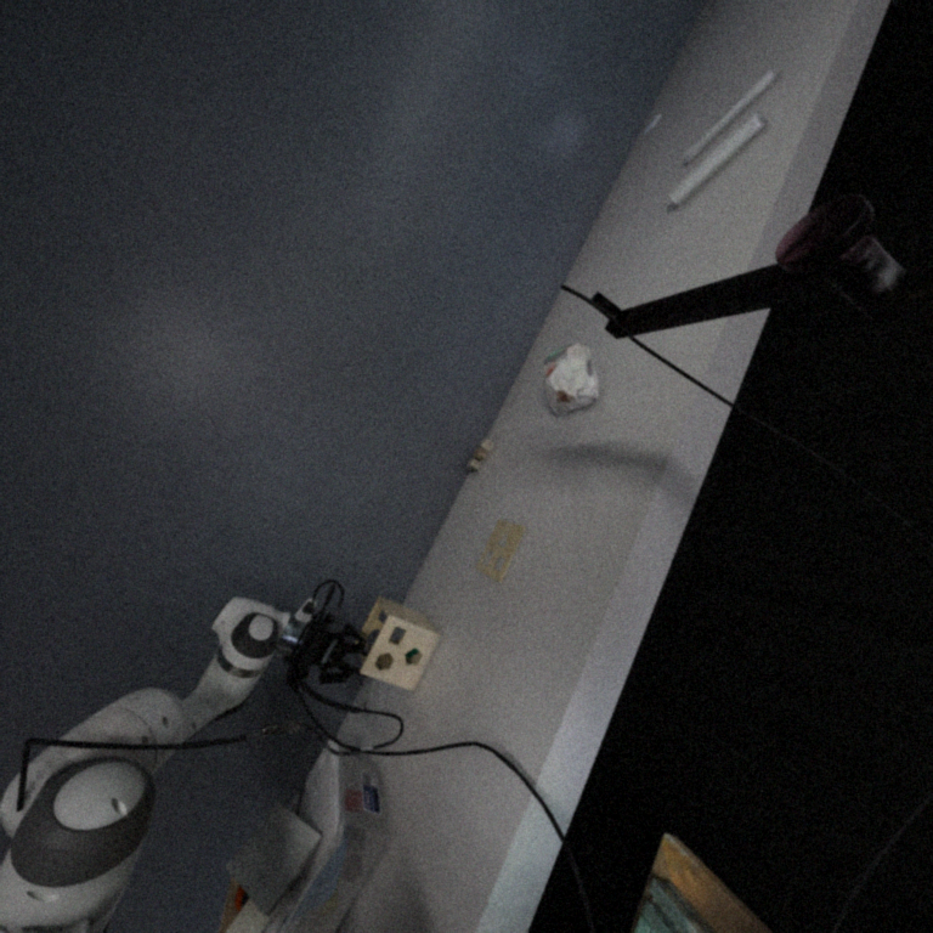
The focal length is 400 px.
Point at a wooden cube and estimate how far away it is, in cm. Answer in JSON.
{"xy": [416, 625], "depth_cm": 95.0}
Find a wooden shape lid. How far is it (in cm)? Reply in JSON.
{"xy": [518, 530], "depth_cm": 90.8}
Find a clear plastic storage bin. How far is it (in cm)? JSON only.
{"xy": [350, 866], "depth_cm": 74.0}
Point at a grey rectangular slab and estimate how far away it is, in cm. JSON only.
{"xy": [252, 866], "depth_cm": 74.2}
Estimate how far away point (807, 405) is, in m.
1.610
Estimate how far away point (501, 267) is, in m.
1.375
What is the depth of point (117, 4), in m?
0.968
